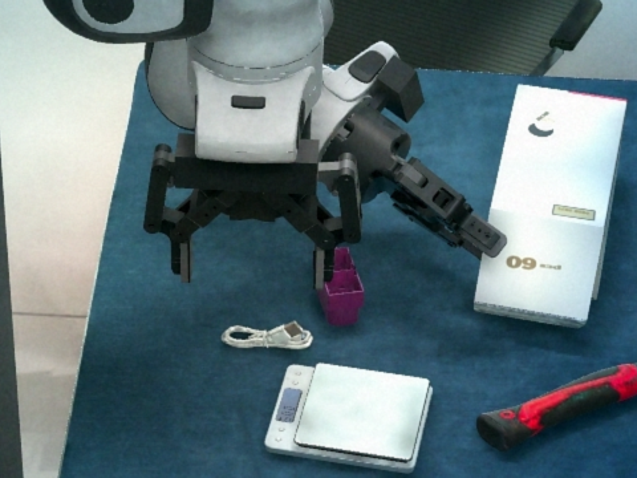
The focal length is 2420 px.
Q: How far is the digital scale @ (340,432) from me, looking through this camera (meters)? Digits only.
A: 1.97
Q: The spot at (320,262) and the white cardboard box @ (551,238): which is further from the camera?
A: white cardboard box @ (551,238)
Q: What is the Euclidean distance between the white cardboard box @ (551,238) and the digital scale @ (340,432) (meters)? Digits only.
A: 0.27
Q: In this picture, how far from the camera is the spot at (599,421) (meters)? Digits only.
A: 2.01
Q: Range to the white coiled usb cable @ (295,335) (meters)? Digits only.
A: 2.06
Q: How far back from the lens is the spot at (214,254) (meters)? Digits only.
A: 2.17
